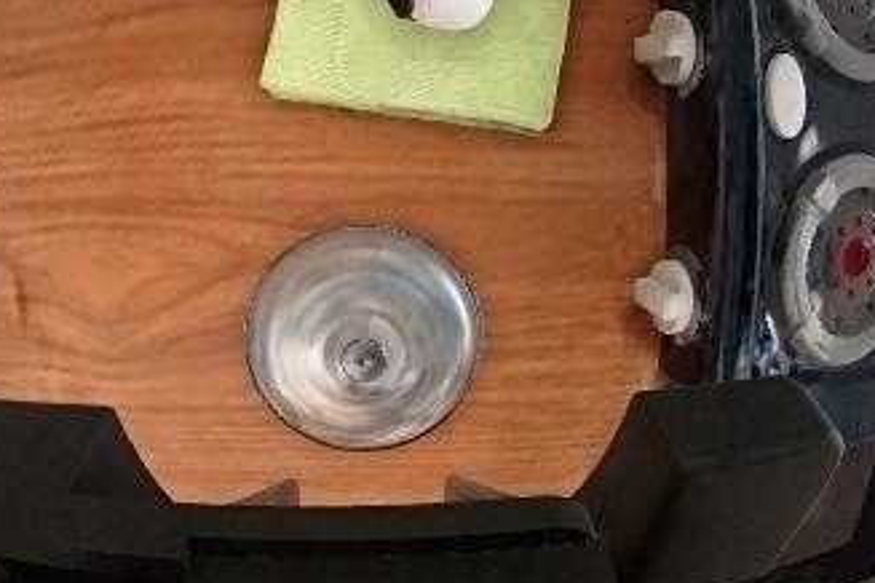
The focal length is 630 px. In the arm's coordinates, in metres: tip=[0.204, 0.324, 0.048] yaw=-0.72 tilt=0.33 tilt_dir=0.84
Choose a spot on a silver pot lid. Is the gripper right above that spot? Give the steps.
Silver pot lid: at (381, 343)
Spot straight below the gripper: (368, 390)
Gap right in the image ≈ 0.005 m
Gap up in the image ≈ 0.017 m
Image right, in the arm's axes = (cos(yaw), sin(yaw)) = (cos(-0.72), sin(-0.72)) = (0.752, -0.659)
Image up, in the arm's axes = (-sin(yaw), cos(yaw)) = (0.659, 0.752)
Move = gap right × image right + gap up × image up = 0.005 × (0.752, -0.659) + 0.017 × (0.659, 0.752) = (0.015, 0.009) m
Goal = tip + move = (0.204, 0.324) + (0.015, 0.009) = (0.219, 0.333) m
Length of the move = √(0.015² + 0.009²) = 0.017 m
Lined up (within 0.02 m)? 0.017 < 0.02, so yes
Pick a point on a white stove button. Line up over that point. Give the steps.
White stove button: at (780, 84)
Spot straight below the gripper: (368, 390)
Gap right in the image ≈ 0.146 m
Gap up in the image ≈ 0.111 m
Image right, in the arm's axes = (cos(yaw), sin(yaw)) = (cos(-0.72), sin(-0.72)) = (0.752, -0.659)
Image up, in the arm's axes = (-sin(yaw), cos(yaw)) = (0.659, 0.752)
Move = gap right × image right + gap up × image up = 0.146 × (0.752, -0.659) + 0.111 × (0.659, 0.752) = (0.183, -0.013) m
Goal = tip + move = (0.204, 0.324) + (0.183, -0.013) = (0.387, 0.311) m
Length of the move = √(0.183² + (-0.013)²) = 0.183 m
Lined up before moving (within 0.02 m)? 0.183 ≥ 0.02, so no
